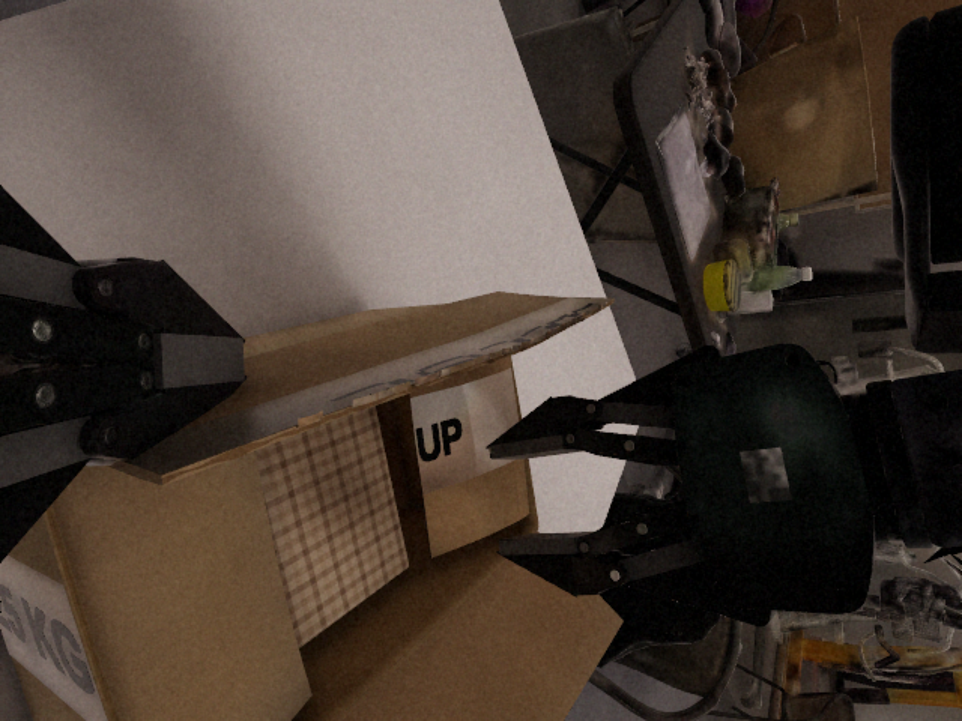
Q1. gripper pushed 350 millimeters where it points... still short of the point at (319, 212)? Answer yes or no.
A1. no

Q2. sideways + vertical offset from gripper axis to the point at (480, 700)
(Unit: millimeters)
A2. right by 74 millimeters, then down by 148 millimeters

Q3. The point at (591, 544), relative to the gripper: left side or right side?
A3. right

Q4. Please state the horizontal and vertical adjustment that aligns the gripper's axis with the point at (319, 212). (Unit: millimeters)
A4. left by 30 millimeters, then up by 87 millimeters

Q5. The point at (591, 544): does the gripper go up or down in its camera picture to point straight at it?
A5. down

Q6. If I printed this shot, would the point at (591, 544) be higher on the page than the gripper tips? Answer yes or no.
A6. no

